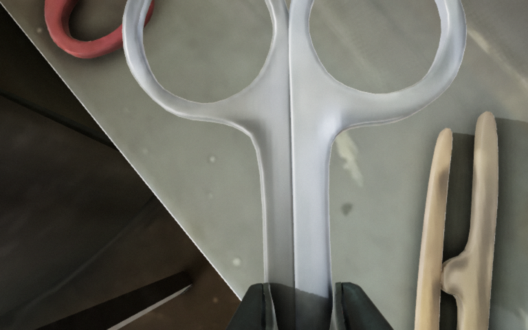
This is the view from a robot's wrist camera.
How far must the arm move sideways so the gripper is aligned with the red scissors near (78, 48)?
=> Left by 0.072 m
Is the scissors near (303, 102) still farther away than 0.05 m along the line the tool tip is pointing?
=> No
Distance from the jaw tips to the red scissors near (78, 48) along the approach axis?
=> 0.123 m
How much distance separates the camera from the point at (432, 95)?
=> 0.102 m
how far do I still have to push forward to be even with the point at (271, 102)
=> 0.020 m
How far do you have to raise or lower the gripper, in its own frame, to point straight at the red scissors near (78, 48)?
=> Up by 0.005 m
Estimate how far the point at (271, 102) sits to the left or right of the gripper tips.
=> Left by 0.005 m
